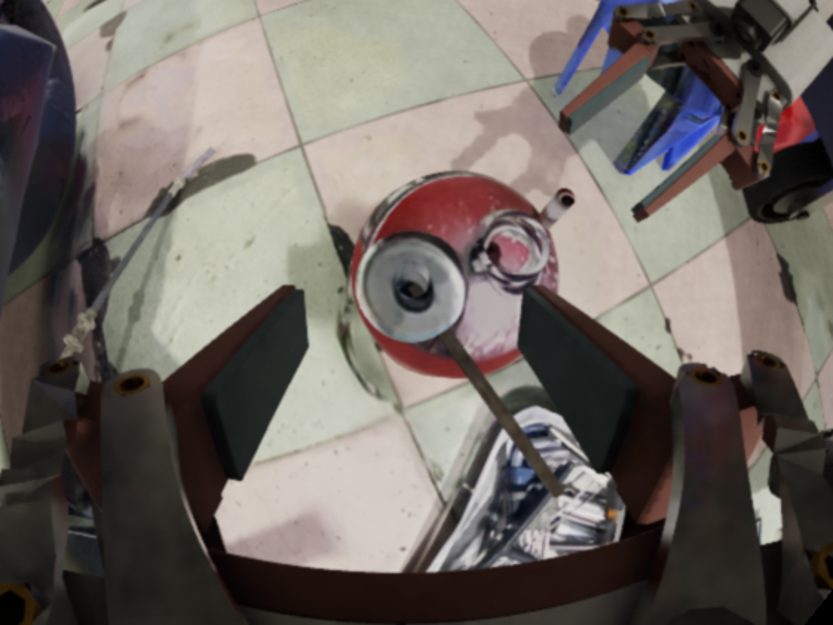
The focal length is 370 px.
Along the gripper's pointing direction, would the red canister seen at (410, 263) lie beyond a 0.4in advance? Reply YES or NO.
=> YES.
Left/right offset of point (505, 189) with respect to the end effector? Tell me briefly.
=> Close to 2.1in to the right.
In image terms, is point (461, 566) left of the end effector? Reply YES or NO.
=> NO.
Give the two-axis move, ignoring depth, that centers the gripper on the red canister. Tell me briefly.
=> Adjust 0.0in to the left and 0.4in up.
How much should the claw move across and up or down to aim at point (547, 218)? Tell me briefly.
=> Move 2.8in to the right and 0.9in up.
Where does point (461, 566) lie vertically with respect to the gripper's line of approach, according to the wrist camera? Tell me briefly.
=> 11.5in down.
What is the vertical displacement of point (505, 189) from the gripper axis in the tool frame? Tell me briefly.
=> Shift 1.4in up to line up.
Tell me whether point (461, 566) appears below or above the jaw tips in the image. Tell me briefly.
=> Point (461, 566) appears below the jaw tips in the image.
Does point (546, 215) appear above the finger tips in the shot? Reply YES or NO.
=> YES.
